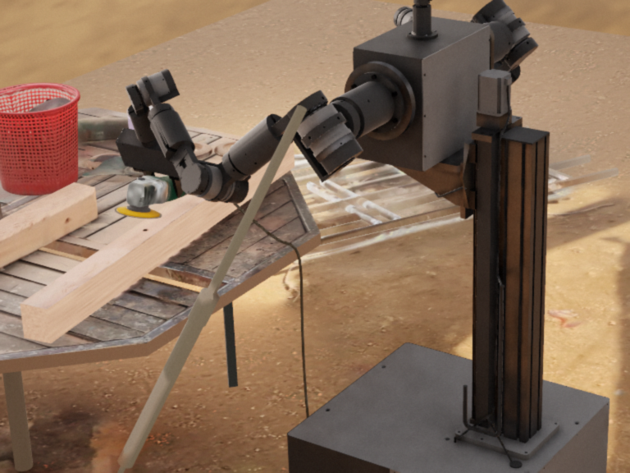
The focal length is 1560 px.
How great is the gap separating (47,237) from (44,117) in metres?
0.367

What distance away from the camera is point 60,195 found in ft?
12.436

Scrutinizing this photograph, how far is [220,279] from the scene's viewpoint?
3006 mm

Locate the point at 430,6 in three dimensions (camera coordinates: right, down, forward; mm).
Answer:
(245, -489, 3318)

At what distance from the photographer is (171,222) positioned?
360.9 centimetres

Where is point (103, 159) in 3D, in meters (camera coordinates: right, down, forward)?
(-0.563, -0.205, 4.164)

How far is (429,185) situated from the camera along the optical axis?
339.8cm

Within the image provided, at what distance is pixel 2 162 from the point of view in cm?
399.7

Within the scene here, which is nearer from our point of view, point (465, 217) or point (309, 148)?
point (309, 148)

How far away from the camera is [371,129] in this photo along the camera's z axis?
318.0 cm

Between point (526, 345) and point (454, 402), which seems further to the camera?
point (454, 402)

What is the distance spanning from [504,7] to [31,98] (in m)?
1.299

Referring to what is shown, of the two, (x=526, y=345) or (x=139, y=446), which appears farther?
(x=526, y=345)

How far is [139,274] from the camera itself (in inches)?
138.37

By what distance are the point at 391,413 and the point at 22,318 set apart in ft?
3.097

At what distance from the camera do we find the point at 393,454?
3.533m

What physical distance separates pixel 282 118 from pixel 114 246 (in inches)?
23.61
